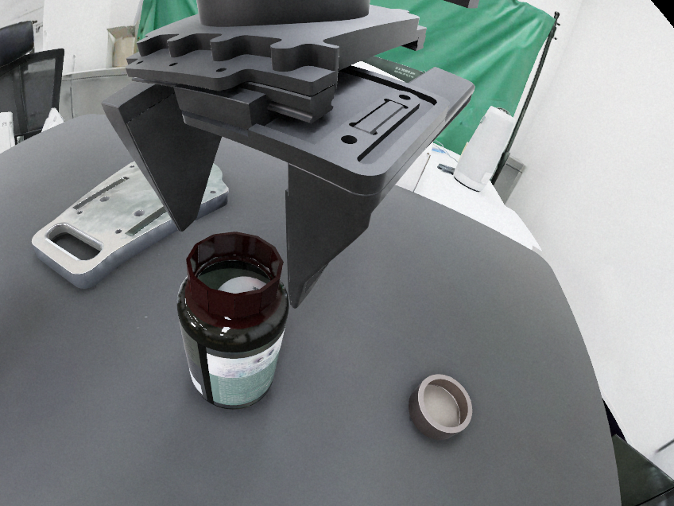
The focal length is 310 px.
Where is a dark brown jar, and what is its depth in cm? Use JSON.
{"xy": [233, 308], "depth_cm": 13.4}
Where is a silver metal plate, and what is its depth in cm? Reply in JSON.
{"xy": [123, 215], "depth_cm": 29.0}
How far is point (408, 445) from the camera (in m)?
0.214
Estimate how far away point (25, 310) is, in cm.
19.6
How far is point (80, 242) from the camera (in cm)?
27.2
